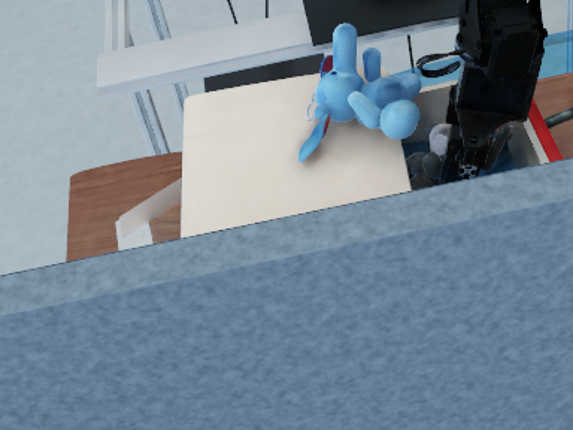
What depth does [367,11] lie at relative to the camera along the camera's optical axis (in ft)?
3.17

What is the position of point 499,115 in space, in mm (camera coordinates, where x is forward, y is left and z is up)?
(682, -138, 64)

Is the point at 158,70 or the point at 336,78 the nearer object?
the point at 336,78

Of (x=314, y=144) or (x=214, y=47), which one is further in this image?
(x=214, y=47)

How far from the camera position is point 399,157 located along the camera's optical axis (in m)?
0.69

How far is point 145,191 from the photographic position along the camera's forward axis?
2.821ft

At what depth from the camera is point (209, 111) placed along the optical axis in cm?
75.4

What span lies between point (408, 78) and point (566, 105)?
0.20 m

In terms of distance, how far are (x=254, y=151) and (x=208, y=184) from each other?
0.133ft

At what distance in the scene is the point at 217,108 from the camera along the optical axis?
2.477 feet

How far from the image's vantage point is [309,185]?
0.69 metres

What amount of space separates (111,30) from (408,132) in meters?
0.48

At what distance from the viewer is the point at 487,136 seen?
26.27 inches

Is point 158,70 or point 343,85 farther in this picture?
point 158,70

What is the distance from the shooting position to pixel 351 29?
0.70 metres

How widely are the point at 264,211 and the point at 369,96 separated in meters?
0.10

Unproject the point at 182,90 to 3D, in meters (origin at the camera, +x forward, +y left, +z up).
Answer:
(1.505, 0.148, 0.178)
